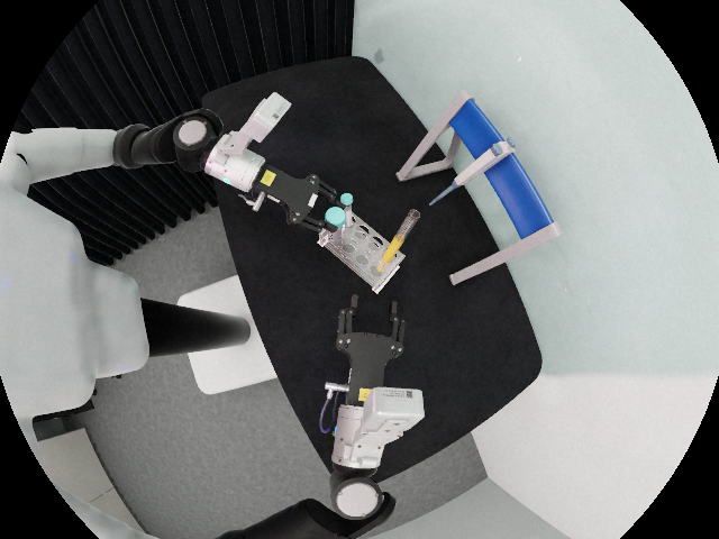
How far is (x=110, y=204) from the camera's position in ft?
2.699

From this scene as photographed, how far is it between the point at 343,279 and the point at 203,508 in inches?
71.42

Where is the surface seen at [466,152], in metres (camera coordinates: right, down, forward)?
(0.269, -0.294, 0.563)

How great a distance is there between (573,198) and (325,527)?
0.624 metres

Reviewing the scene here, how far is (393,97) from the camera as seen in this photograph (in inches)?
26.81

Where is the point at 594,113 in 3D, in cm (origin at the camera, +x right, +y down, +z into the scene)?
(36.2, -23.9, 22.5)

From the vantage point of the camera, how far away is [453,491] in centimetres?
111.6

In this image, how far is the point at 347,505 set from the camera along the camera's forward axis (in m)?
0.197

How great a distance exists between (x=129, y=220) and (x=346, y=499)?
5.066ft

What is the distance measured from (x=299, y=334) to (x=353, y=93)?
2.292ft

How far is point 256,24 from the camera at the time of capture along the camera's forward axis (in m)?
0.546

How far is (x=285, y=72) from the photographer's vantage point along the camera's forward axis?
670mm

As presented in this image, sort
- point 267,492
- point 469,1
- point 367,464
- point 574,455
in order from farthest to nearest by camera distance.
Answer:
point 267,492 → point 574,455 → point 469,1 → point 367,464

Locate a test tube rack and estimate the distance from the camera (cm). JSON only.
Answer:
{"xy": [361, 261], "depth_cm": 54.3}

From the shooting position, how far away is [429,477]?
44.64 inches

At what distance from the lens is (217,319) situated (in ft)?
2.337

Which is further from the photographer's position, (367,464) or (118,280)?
(118,280)

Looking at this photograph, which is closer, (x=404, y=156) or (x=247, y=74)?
(x=404, y=156)
